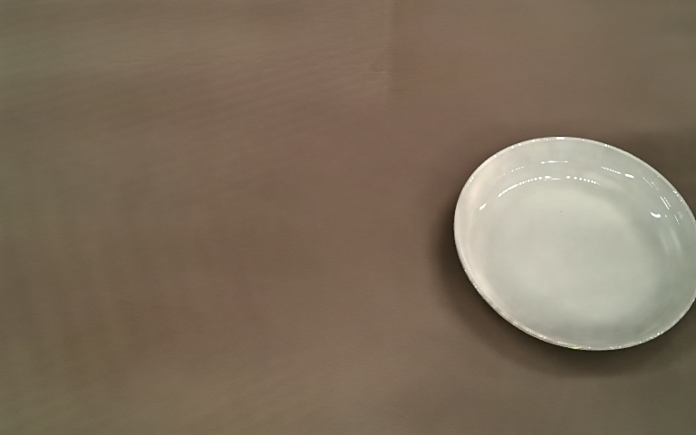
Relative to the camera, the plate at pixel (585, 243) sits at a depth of 1.28 metres.
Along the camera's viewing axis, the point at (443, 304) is 1.24 metres out.
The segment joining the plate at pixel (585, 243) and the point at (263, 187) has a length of 0.26 metres.
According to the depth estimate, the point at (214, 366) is 1.19 metres from the camera.
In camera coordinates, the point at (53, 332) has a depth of 1.19 metres.
